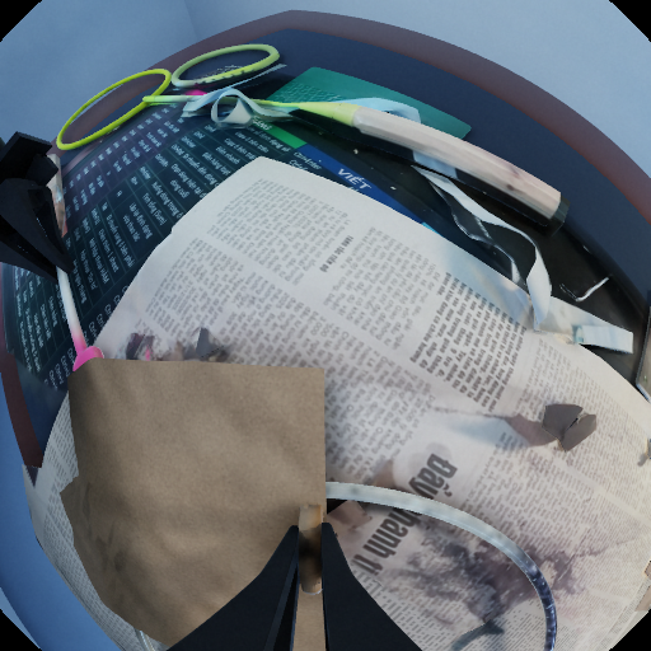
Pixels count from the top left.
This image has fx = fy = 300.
1. Can you tell how far the racket seen at (267, 60) is from the camera? A rough figure will do.
0.26 m.
2. Can you tell how far point (321, 366) is from the camera? A rough figure will do.
0.13 m.
3. Can you tell how far point (116, 157) is from the camera? A rough figure will do.
0.23 m.
4. Can you tell how far point (107, 385) is from the camera? A rough figure will do.
0.12 m.
5. Can you tell how far point (276, 198) is from the camera? A rough figure will do.
0.16 m.
6. Can you tell how far point (363, 460) is from the camera? A rough figure will do.
0.12 m.
